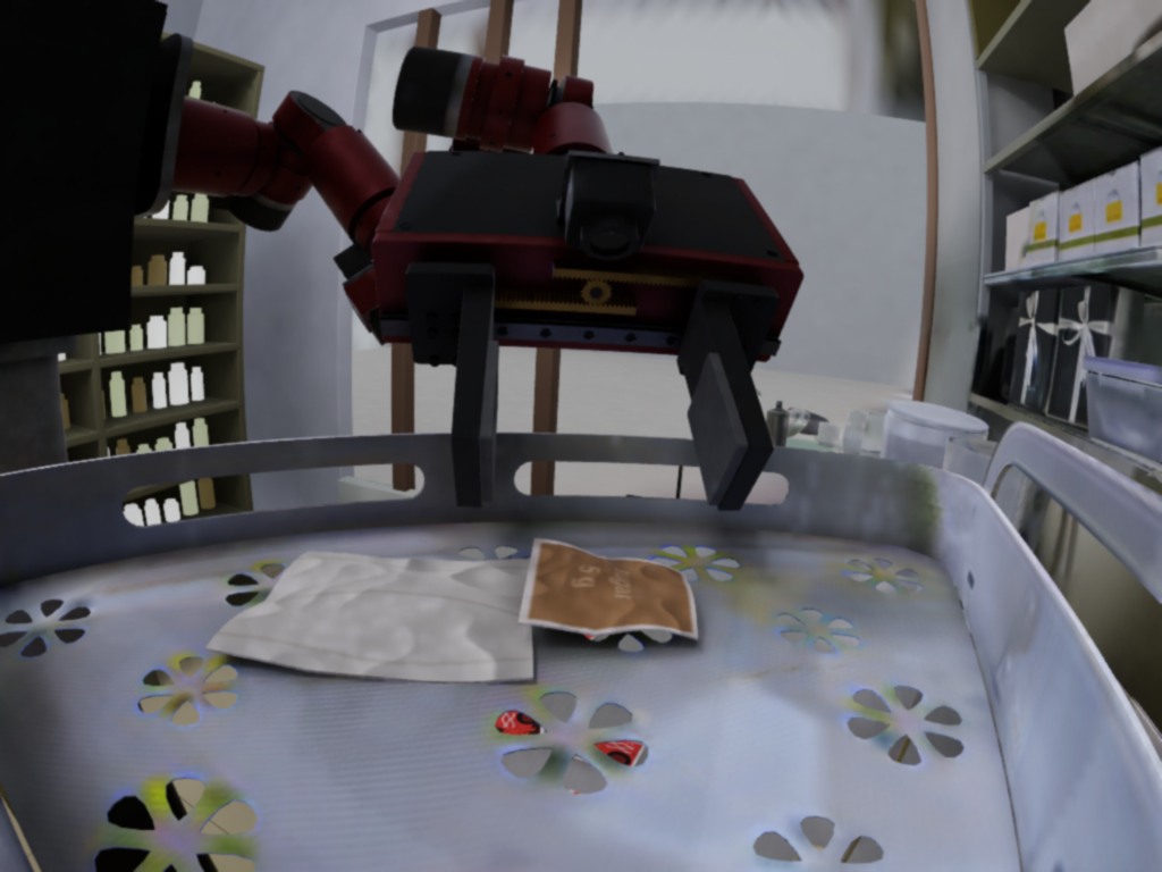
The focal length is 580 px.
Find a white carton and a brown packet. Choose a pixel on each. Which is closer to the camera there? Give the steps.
White carton: at (1043, 237), depth ≈ 79.7 cm
Brown packet: at (658, 596), depth ≈ 14.1 cm
Comparison: 14.1 < 79.7
Closer: brown packet
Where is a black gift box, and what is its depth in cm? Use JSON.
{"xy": [1037, 335], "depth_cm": 86.0}
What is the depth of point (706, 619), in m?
0.139
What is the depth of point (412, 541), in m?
0.173
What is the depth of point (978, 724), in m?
0.091
